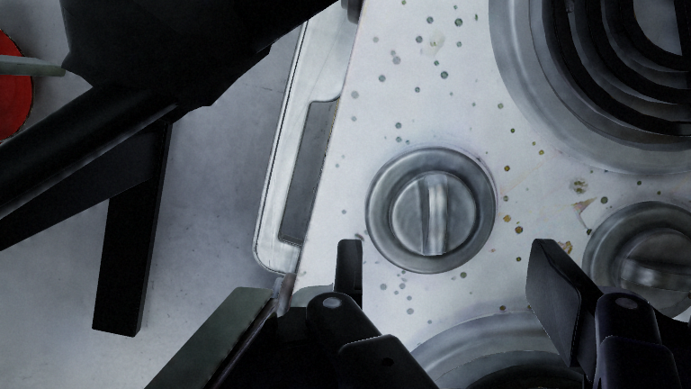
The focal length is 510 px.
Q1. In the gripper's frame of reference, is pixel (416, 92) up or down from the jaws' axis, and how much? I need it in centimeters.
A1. up by 4.7 centimeters

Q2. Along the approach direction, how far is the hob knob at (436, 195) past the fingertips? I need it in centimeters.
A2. about 2.5 centimeters

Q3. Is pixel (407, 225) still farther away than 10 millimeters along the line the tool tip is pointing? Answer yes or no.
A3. yes

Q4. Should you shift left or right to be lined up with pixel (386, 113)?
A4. left

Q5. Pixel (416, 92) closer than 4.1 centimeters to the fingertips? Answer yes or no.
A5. no

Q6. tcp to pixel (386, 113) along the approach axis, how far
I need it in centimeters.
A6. about 4.9 centimeters

